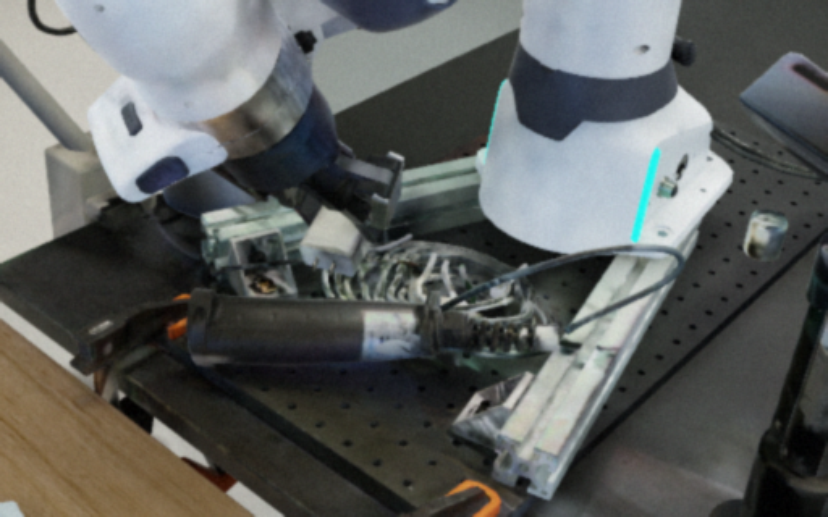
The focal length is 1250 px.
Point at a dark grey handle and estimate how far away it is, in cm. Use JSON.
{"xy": [214, 314], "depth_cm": 84.8}
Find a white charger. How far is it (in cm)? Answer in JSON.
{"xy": [342, 254], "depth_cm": 84.6}
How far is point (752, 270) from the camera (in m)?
1.016
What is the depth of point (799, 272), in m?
1.041
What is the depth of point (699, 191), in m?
1.003
